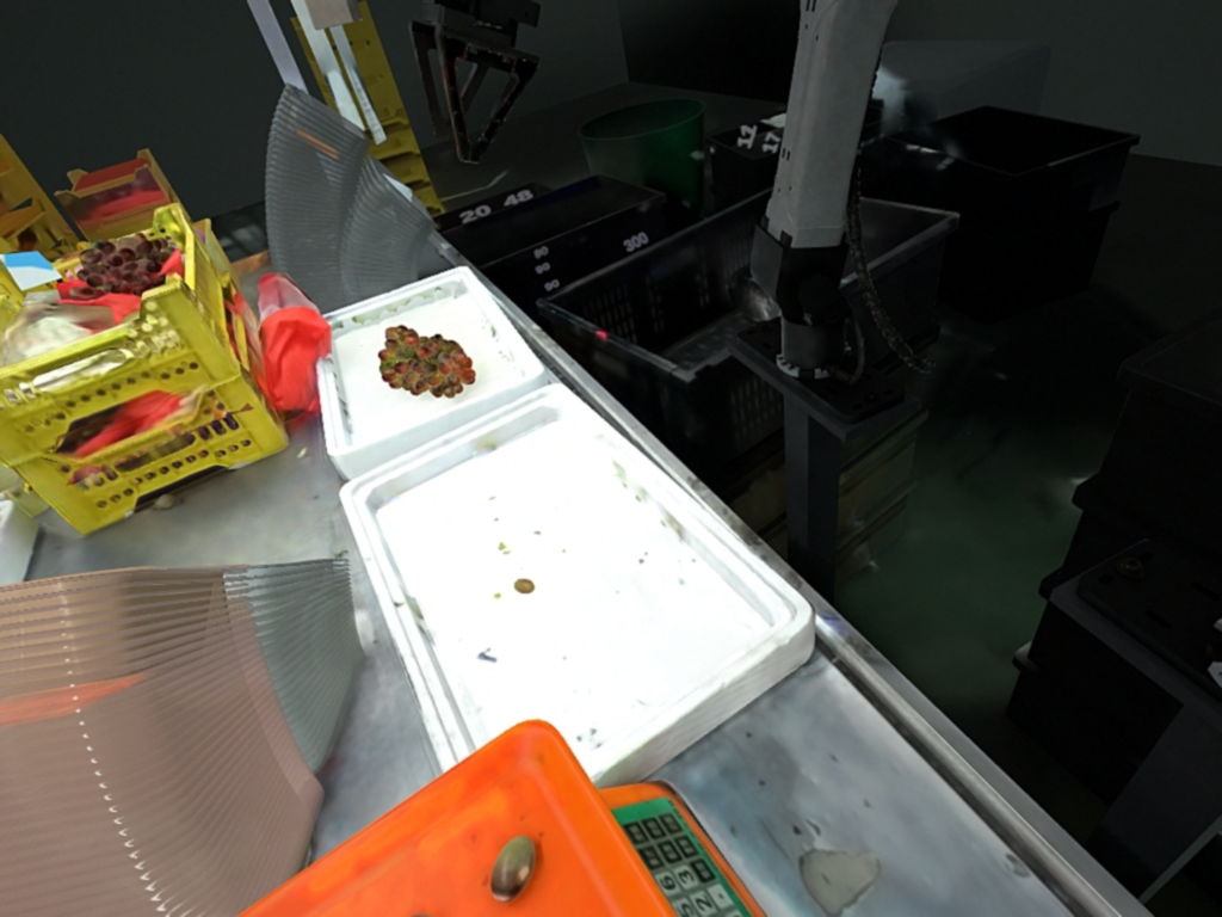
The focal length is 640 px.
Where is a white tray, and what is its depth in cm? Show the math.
Position in the image: (672, 621)
Opposite edges: (405, 674), (719, 521)
Size in pixels = sqrt((719 - 405)^2 + (674 - 521)^2) = 349 px
Real size: about 30.0 cm
Depth = focal length * real size / size in pixels = 640 * 30.0 / 349 = 55.0 cm
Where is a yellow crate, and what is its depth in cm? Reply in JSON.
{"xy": [100, 509], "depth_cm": 85.5}
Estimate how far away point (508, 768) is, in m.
0.387
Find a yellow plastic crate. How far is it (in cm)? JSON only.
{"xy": [36, 425], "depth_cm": 77.5}
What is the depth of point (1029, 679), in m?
1.071
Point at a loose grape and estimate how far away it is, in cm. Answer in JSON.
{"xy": [522, 857], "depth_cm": 33.5}
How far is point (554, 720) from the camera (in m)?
0.514
